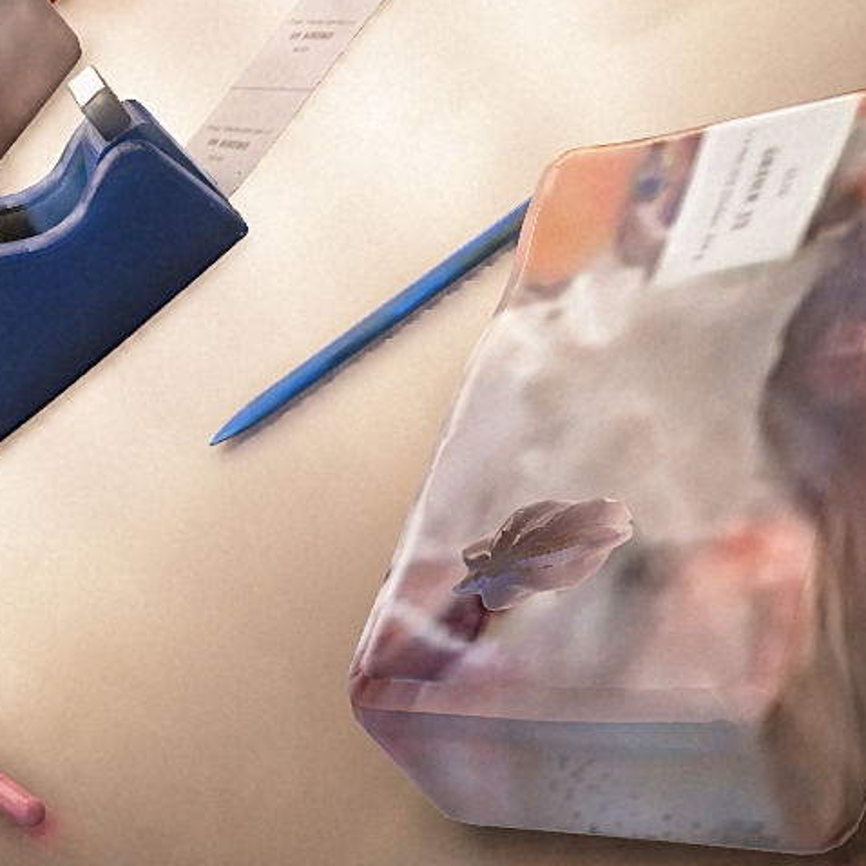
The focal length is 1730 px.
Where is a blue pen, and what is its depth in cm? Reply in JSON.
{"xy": [511, 229], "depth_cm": 55.0}
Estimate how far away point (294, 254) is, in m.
0.63
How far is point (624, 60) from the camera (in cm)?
57.5
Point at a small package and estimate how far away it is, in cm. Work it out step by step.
Position in the image: (665, 325)
Opposite edges: (584, 833), (761, 112)
Apparent size = √((761 − 584)² + (833 − 112)²) = 742 px
Physical size ≈ 18.5 cm
Distance = focal length × physical size ÷ apparent size = 1730 × 18.5 ÷ 742 = 43.1 cm
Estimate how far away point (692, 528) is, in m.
0.36
